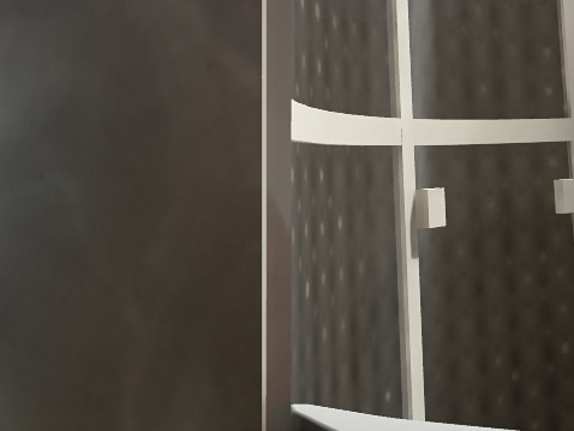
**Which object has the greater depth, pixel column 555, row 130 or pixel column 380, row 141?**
pixel column 555, row 130

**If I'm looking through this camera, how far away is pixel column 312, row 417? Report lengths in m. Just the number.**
0.079

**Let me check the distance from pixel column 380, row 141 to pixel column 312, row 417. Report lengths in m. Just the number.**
0.099

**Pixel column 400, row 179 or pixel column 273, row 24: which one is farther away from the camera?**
pixel column 400, row 179

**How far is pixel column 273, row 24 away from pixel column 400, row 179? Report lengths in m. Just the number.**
0.104

